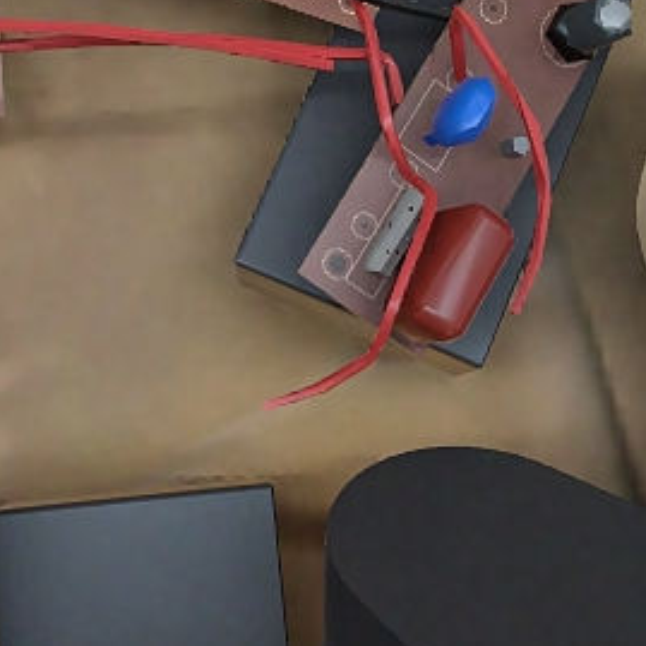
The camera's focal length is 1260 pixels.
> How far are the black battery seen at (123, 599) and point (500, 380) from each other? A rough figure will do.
about 5 cm
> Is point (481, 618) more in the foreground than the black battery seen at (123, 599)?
yes
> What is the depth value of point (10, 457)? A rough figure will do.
about 15 cm
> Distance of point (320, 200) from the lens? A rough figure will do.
about 13 cm
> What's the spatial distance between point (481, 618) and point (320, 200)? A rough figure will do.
about 5 cm
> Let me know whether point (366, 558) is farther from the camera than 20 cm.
no
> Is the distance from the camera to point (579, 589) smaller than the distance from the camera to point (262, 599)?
yes
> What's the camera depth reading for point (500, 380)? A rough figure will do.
about 15 cm
